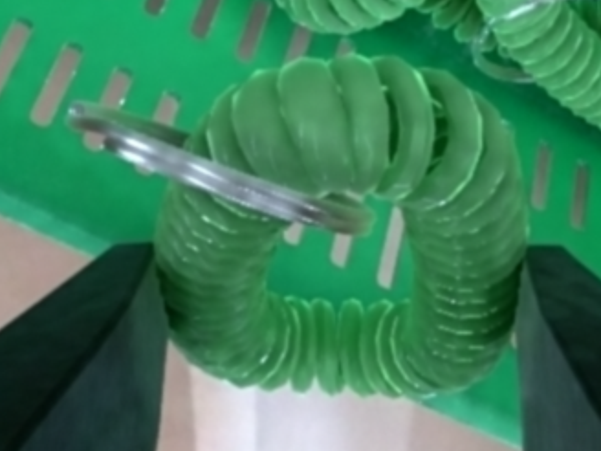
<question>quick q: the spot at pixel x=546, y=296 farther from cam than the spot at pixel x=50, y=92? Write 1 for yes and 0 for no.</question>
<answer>0</answer>
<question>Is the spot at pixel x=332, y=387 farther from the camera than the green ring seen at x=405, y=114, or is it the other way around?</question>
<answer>the spot at pixel x=332, y=387</answer>
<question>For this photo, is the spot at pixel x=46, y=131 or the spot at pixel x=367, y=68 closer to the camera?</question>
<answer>the spot at pixel x=367, y=68</answer>
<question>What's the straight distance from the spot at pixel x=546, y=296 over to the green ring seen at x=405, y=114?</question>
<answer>2.2 centimetres</answer>
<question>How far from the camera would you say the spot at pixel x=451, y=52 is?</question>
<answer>20.1 centimetres</answer>
